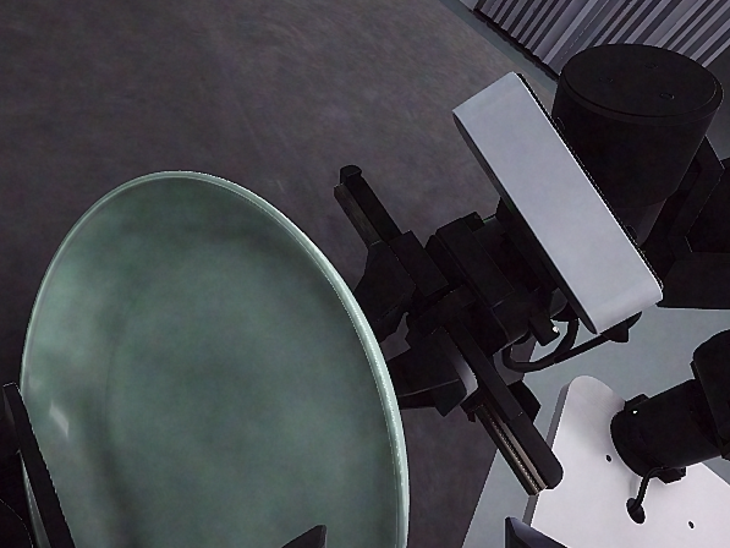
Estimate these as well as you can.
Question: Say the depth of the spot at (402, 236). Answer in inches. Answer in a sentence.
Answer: From the look of it, the spot at (402, 236) is 8.4 in from the camera.

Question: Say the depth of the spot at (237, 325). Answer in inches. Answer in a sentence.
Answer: From the look of it, the spot at (237, 325) is 7.4 in from the camera.

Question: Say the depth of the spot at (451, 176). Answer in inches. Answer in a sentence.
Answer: From the look of it, the spot at (451, 176) is 20.8 in from the camera.

